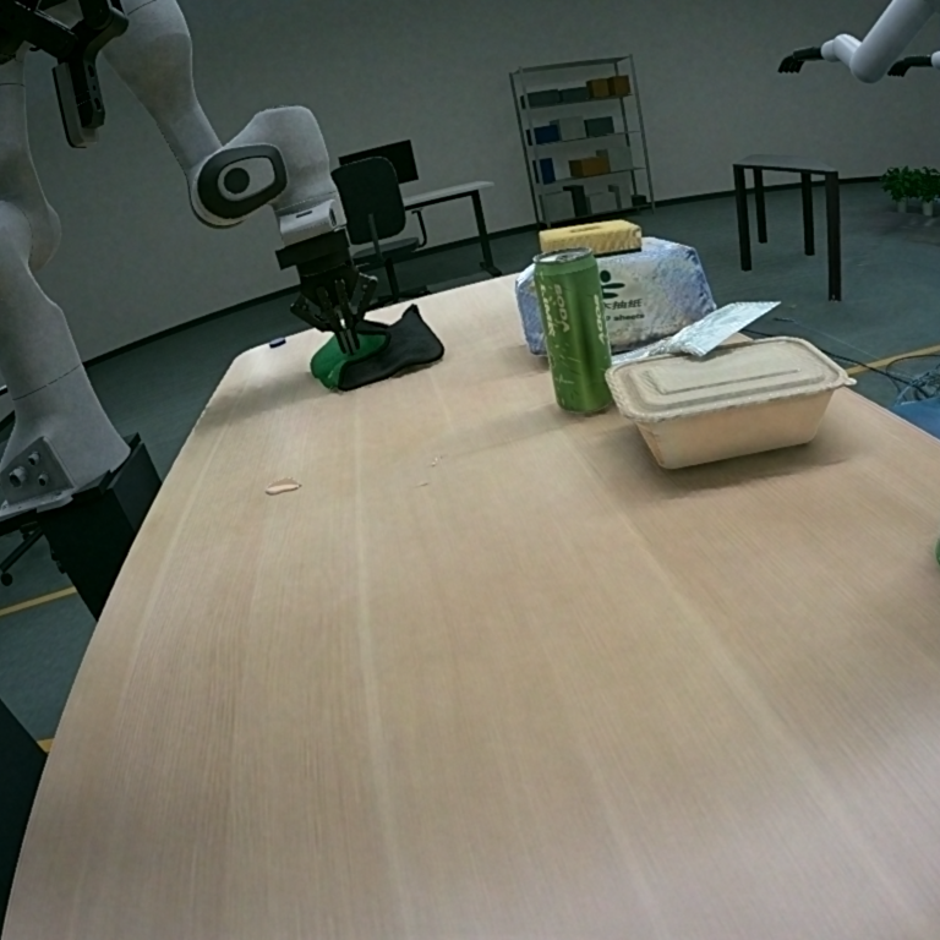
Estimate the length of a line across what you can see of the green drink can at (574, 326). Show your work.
Physical size ~ 15.4 cm
Opposite edges: (561, 248), (589, 412)
Apparent size = sqrt((589 - 561)**2 + (412 - 248)**2) = 166 px
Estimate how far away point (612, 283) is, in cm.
68.3
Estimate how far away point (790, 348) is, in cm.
50.8
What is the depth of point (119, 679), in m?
0.360
